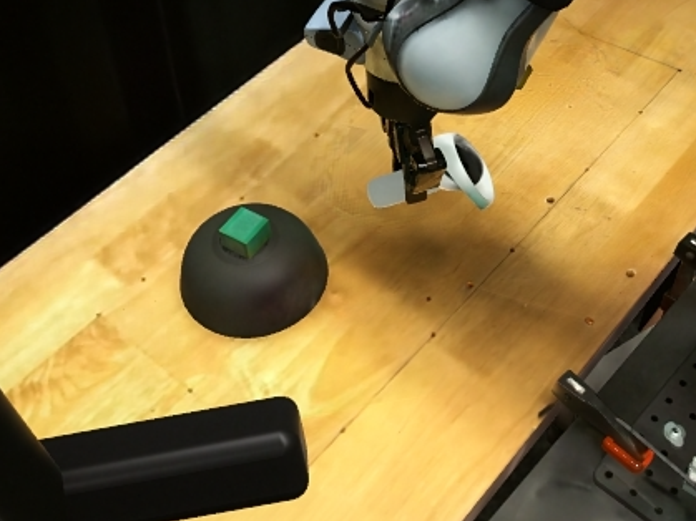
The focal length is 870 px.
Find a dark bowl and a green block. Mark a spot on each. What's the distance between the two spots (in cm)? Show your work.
Dark bowl: at (269, 294), depth ≈ 90.6 cm
Green block: at (236, 234), depth ≈ 90.2 cm
Gap in the image plane ≈ 7.1 cm
Depth gap = 90.6 − 90.2 = 0.4 cm
Distance = √(gap in the image plane² + depth gap²) = √(7.1² + 0.4²) = 7.1 cm
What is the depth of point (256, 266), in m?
0.911
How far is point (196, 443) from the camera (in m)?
0.308
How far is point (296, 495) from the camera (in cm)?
31.2
